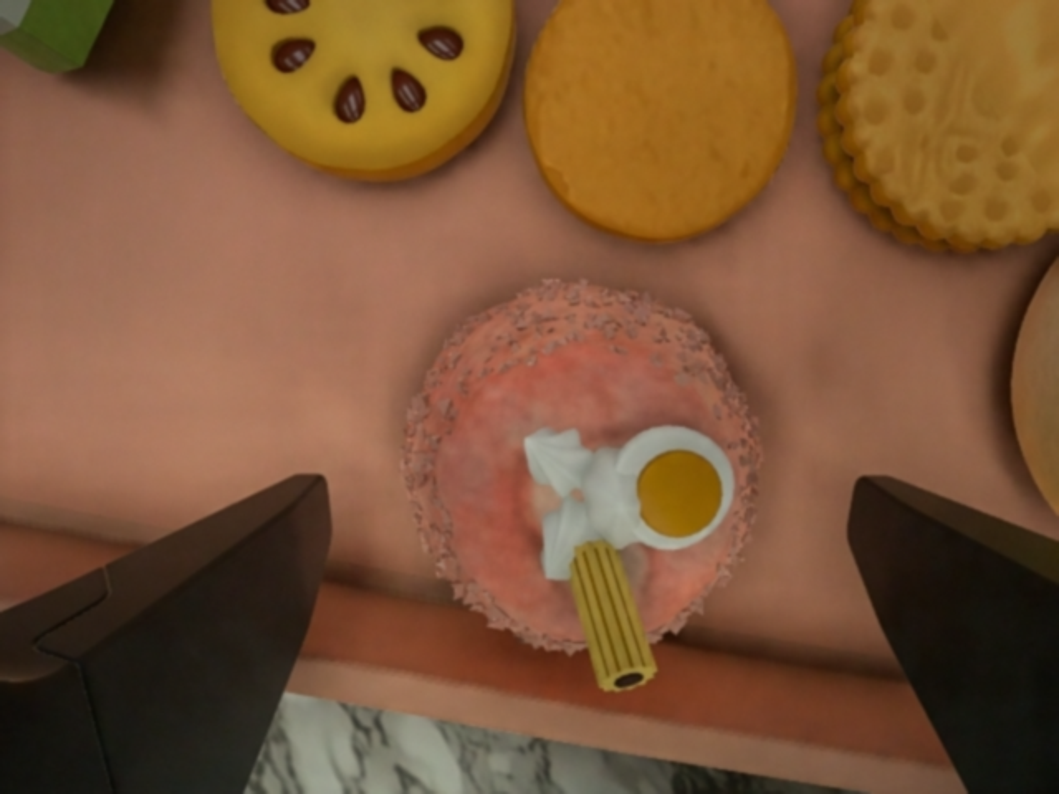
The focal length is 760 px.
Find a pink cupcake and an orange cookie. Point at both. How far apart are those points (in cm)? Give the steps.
Pink cupcake: at (581, 435), depth ~ 9.9 cm
Orange cookie: at (627, 114), depth ~ 11.7 cm
Difference across the image ~ 4.9 cm
Depth difference = 11.7 - 9.9 = 1.8 cm
Total distance = sqrt(difference across the image**2 + depth difference**2) = sqrt(4.9**2 + 1.8**2) = 5.2 cm
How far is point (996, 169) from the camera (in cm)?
11.2
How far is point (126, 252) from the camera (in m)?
0.127
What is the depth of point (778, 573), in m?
0.133
